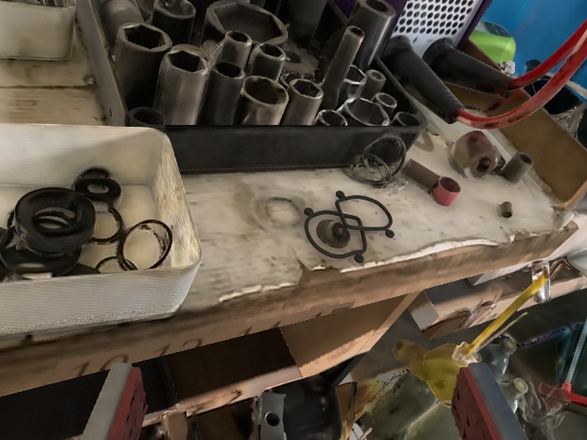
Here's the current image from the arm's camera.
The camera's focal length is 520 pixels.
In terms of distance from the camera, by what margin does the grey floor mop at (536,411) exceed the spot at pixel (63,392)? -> 741 millimetres.
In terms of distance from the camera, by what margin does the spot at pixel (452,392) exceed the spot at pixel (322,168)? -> 106 millimetres.
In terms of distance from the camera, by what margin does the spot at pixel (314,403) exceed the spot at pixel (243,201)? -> 318 millimetres.
